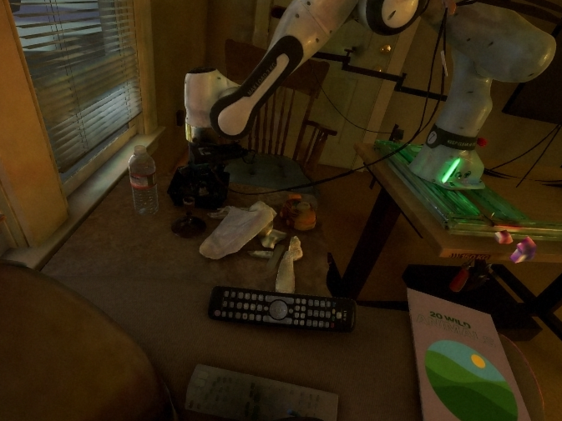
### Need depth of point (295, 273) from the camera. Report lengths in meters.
roughly 0.734 m

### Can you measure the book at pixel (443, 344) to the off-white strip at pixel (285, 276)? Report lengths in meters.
roughly 0.353 m

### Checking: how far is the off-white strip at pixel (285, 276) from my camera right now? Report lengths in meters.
roughly 0.712 m

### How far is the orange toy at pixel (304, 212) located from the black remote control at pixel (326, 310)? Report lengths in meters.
roughly 0.468 m

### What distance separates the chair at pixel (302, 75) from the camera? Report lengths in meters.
roughly 1.502 m

